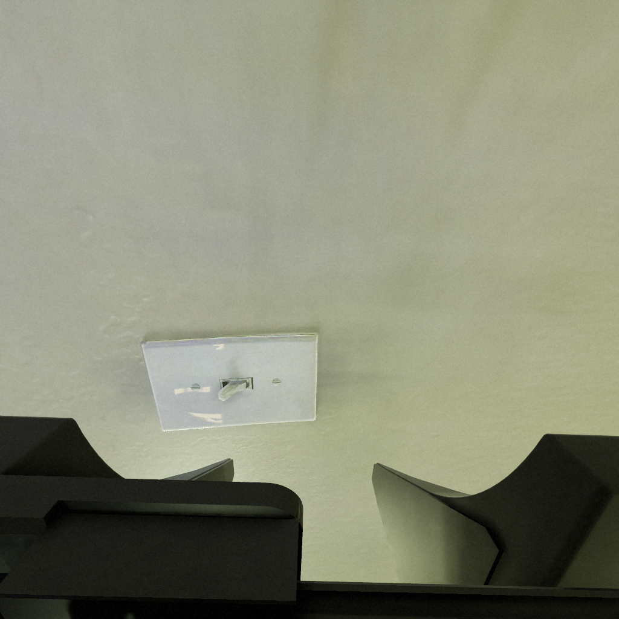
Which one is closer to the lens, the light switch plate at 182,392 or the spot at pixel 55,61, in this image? the spot at pixel 55,61
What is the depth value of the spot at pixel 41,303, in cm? approximately 17.5 cm
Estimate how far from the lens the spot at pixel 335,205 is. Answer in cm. approximately 17.3 cm
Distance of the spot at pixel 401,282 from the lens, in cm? approximately 19.6 cm
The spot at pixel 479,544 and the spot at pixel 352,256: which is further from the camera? the spot at pixel 352,256
